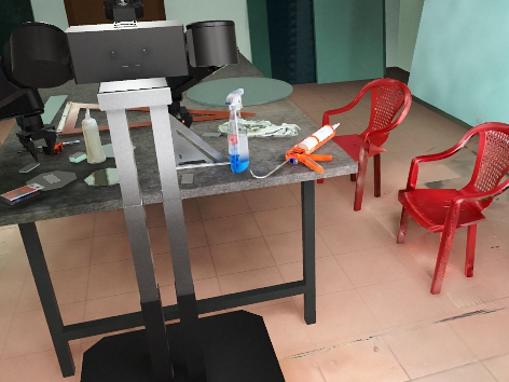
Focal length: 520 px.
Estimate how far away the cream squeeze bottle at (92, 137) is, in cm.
179.1
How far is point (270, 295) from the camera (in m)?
2.087
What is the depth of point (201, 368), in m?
1.541
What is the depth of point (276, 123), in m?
2.212
